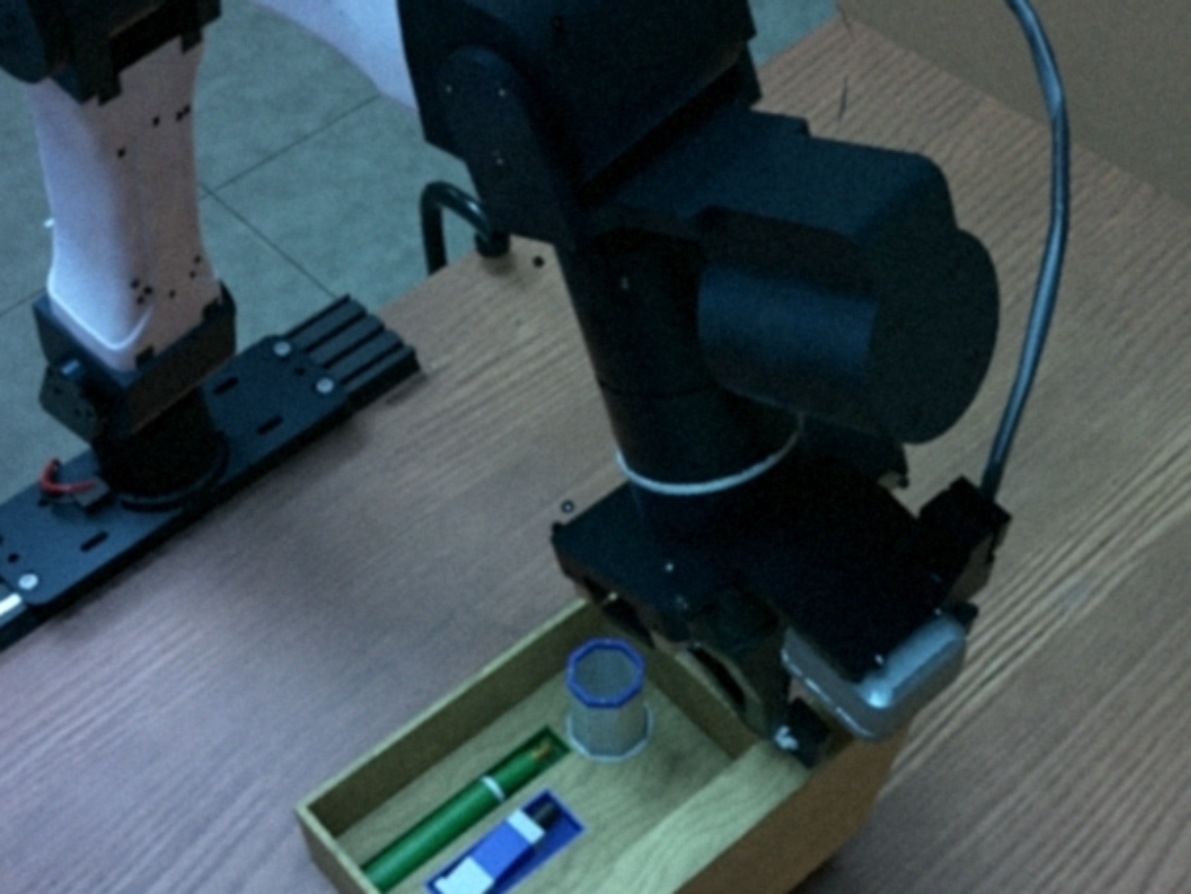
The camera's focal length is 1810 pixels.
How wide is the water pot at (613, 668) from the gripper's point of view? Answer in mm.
Just about 34 millimetres.
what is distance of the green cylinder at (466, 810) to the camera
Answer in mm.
Maybe 834 millimetres.
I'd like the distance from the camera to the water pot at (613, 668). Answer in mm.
The depth is 859 millimetres.
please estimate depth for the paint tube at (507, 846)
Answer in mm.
The depth is 823 millimetres.
